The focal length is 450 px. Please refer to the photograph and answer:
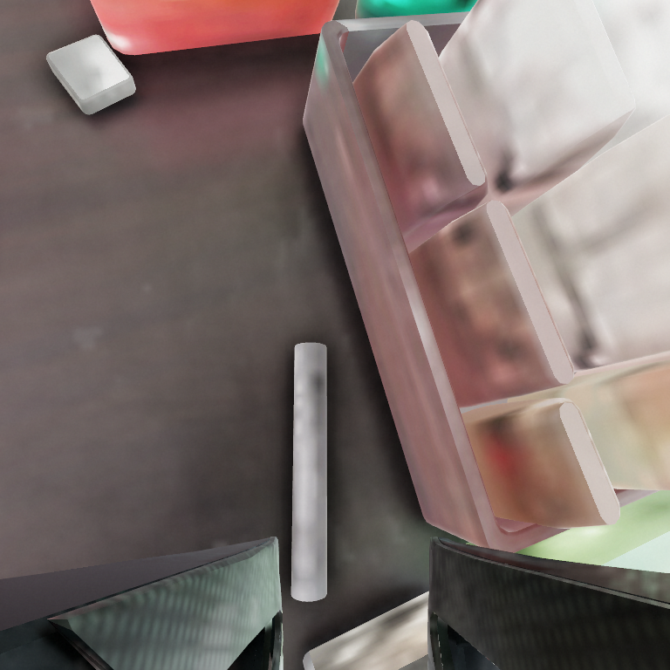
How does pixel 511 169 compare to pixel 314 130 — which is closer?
pixel 511 169

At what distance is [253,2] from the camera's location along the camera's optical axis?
146mm

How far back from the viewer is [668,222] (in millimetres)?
91

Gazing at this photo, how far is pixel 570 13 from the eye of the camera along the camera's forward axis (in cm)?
10.1

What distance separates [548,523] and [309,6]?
0.173m

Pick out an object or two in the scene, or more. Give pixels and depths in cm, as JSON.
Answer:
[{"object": "reddish-brown tray", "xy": [435, 468], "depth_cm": 12.2}, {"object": "thin grey rod", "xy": [316, 539], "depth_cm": 12.4}, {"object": "small grey block", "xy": [90, 85], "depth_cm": 14.2}]

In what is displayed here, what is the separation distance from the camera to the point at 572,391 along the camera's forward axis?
11.9 centimetres

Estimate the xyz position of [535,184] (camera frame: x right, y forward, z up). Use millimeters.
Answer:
(54, 123, 41)

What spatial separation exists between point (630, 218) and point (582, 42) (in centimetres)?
4.1

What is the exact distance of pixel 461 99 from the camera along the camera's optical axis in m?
0.128

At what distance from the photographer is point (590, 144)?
10.8cm

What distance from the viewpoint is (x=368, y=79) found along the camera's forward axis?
12.4cm

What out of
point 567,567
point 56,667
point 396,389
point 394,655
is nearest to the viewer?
point 56,667

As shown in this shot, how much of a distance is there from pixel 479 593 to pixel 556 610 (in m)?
0.016

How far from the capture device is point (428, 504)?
5.23 inches

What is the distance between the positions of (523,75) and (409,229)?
45 millimetres

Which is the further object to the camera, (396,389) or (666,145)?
(396,389)

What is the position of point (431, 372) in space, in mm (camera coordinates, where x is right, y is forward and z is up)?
(23, 110, -9)
